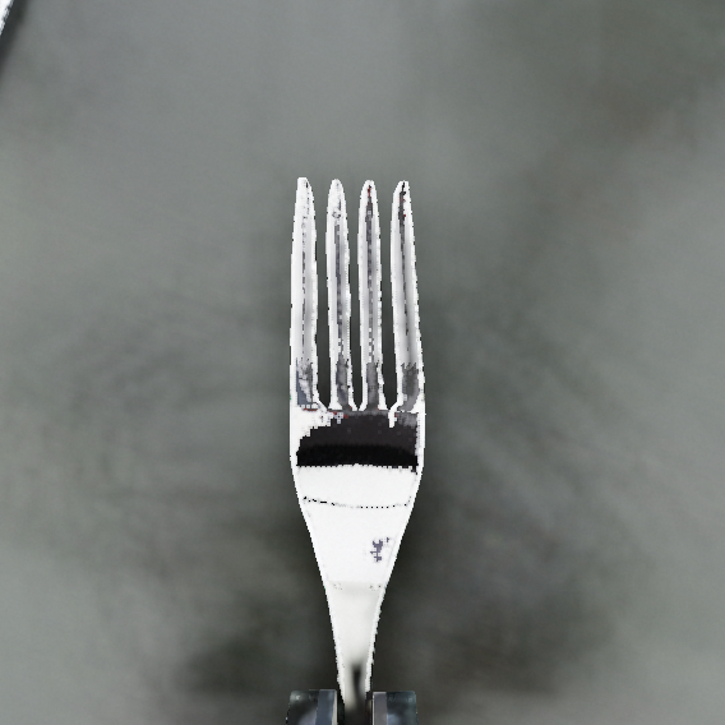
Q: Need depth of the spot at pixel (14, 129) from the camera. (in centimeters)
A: 17.6
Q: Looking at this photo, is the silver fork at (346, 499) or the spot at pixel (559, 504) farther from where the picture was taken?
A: spot at pixel (559, 504)
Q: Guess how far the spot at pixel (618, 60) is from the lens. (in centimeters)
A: 17.6
